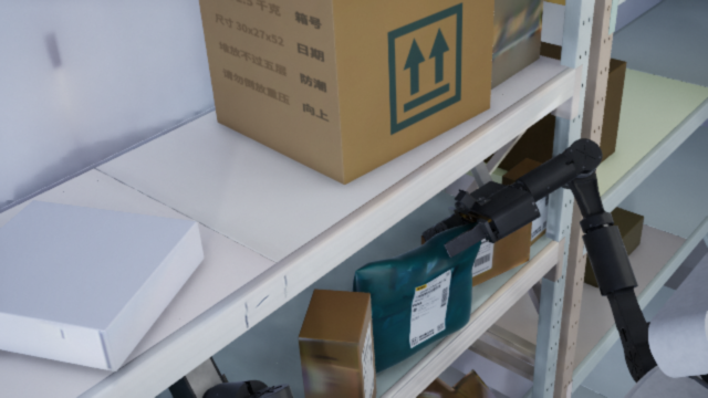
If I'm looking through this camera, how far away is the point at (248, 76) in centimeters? roughly 118.0 cm
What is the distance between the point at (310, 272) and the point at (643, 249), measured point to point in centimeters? roughly 159.7 cm
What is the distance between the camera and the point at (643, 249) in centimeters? roughly 234.9 cm
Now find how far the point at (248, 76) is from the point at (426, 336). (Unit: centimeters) roughly 50.3 cm
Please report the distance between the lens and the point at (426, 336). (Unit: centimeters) roughly 133.9 cm
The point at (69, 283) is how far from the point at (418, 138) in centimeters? roughly 53.6 cm
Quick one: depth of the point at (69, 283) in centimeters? roughly 86.9 cm
